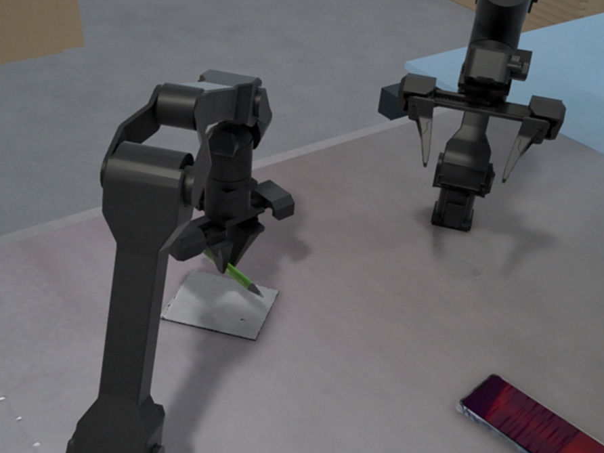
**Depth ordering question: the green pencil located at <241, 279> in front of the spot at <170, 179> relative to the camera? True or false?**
false

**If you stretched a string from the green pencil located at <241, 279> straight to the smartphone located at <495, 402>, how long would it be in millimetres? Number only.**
352

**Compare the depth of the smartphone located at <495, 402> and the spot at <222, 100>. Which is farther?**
smartphone located at <495, 402>

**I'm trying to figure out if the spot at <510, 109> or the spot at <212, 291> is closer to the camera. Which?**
spot at <510, 109>

